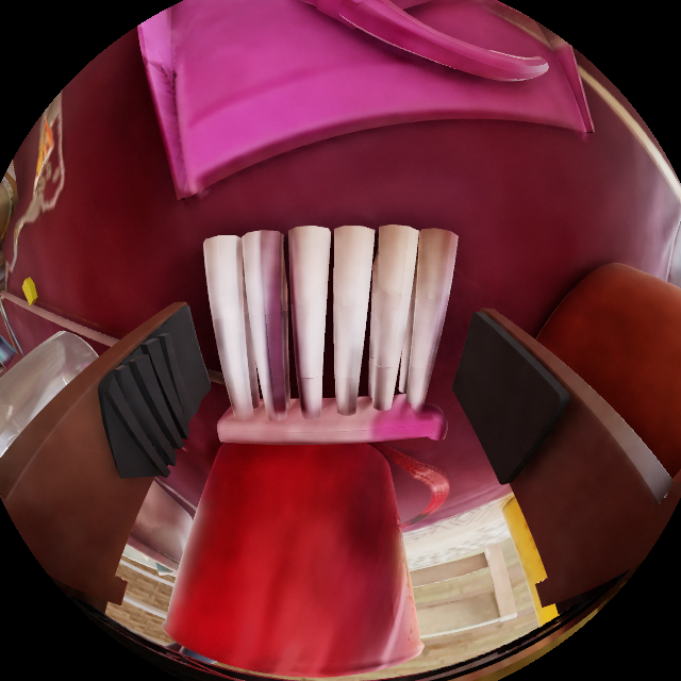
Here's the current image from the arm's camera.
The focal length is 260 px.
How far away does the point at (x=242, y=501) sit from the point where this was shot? ~6.7 centimetres
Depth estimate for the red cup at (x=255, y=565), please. ~4.7 centimetres
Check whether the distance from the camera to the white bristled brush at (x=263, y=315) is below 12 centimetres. Yes
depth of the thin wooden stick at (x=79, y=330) ~7.4 centimetres
